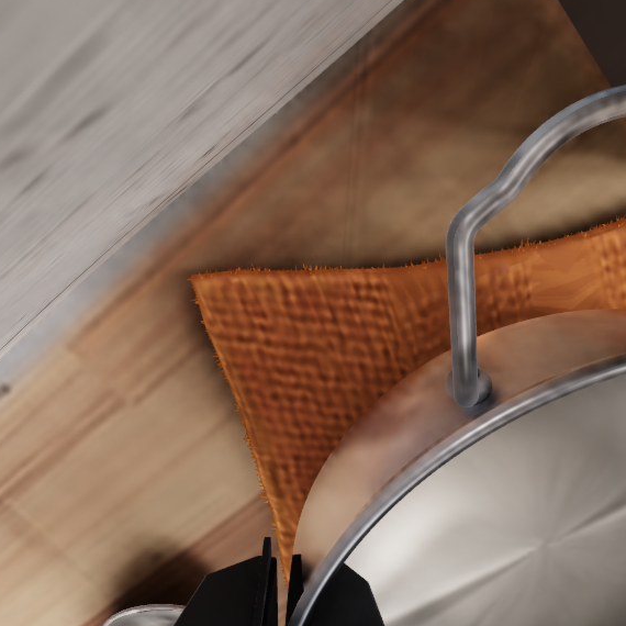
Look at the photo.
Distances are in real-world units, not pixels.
need distance the spot at pixel (570, 169) to the spot at pixel (568, 364)
Roughly is fine.
=> ~5 centimetres.
camera to the spot at pixel (568, 364) longer than camera to the spot at pixel (422, 48)? Return a boolean.
=> False
What's the z-distance of the spot at pixel (200, 571) from the camera? Roughly is fine.
=> ~12 centimetres.
Am I right that the spot at pixel (587, 65) is closer to the camera than the spot at pixel (131, 544), or not? Return a boolean.
=> True
Which one is deeper in the image, the spot at pixel (570, 169) or the spot at pixel (516, 337)?
=> The spot at pixel (570, 169).
